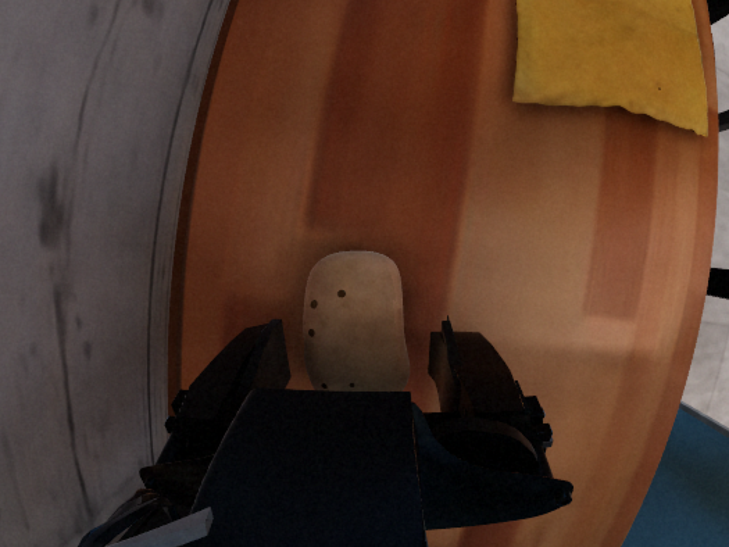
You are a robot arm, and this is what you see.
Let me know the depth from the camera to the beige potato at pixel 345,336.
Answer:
~125 millimetres.
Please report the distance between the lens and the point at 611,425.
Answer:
~159 millimetres.
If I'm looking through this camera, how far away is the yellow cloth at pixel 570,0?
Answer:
~137 millimetres.
